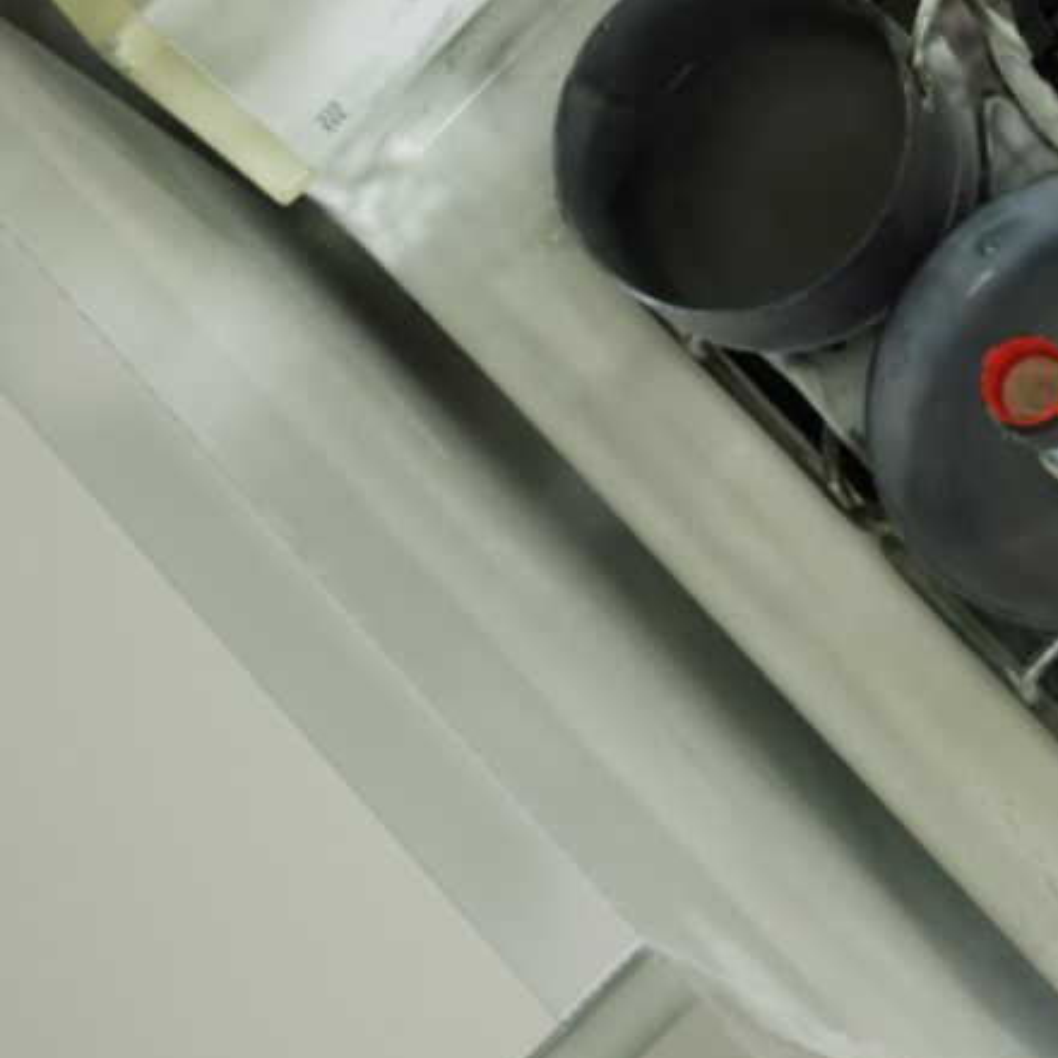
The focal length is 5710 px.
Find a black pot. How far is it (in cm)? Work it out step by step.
Position in the image: (717, 135)
Endpoints: (555, 178), (956, 124)
Size in the image = √((956 - 555)² + (178 - 124)²) = 405 px
True size ≈ 17.6 cm
Depth = focal length · true size / size in the image = 5710 · 17.6 / 405 = 248.1 cm
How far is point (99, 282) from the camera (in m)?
2.052
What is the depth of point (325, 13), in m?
2.440
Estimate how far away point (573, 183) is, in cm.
248.4
